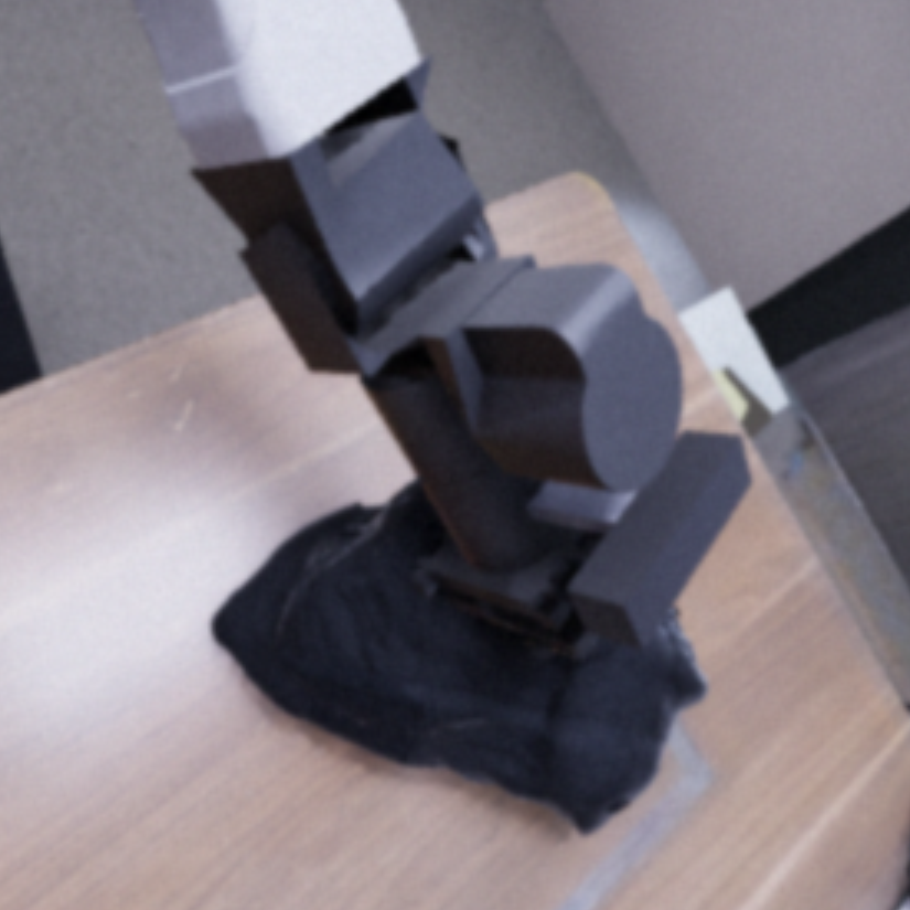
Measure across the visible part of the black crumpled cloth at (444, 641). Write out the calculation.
Real span ≈ 25.5 cm
Endpoints: (268, 556), (665, 749)
Span in the image = √((665 − 268)² + (749 − 556)²) = 441 px
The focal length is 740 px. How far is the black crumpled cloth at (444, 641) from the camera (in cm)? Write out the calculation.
Depth = focal length × real span / span in the image = 740 × 25.5 / 441 = 42.8 cm
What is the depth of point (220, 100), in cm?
20.8
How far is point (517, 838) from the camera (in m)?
0.494
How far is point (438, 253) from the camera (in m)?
0.262
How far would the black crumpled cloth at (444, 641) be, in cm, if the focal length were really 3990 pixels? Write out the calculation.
Depth = focal length × real span / span in the image = 3990 × 25.5 / 441 = 230.7 cm
